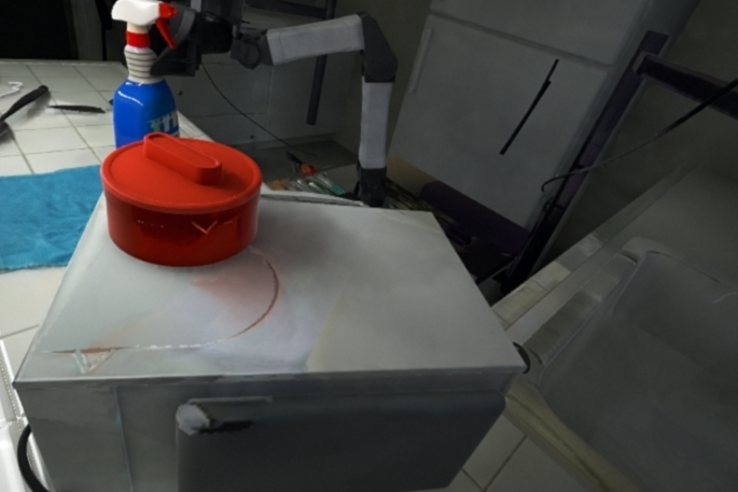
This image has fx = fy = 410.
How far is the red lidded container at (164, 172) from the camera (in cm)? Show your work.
Actual size ≈ 12.1 cm
Opposite edges: (102, 162), (259, 189)
Size in the image = √((259 − 102)² + (189 − 162)²) = 159 px
Distance = focal length × actual size / size in the image = 410 × 12.1 / 159 = 31.2 cm
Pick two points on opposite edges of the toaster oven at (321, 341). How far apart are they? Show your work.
Actual size ≈ 33.2 cm
Opposite edges: (21, 362), (504, 329)
Size in the image = √((504 − 21)² + (362 − 329)²) = 484 px
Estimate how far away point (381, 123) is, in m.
0.892
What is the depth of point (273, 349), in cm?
27.4
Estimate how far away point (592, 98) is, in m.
1.497
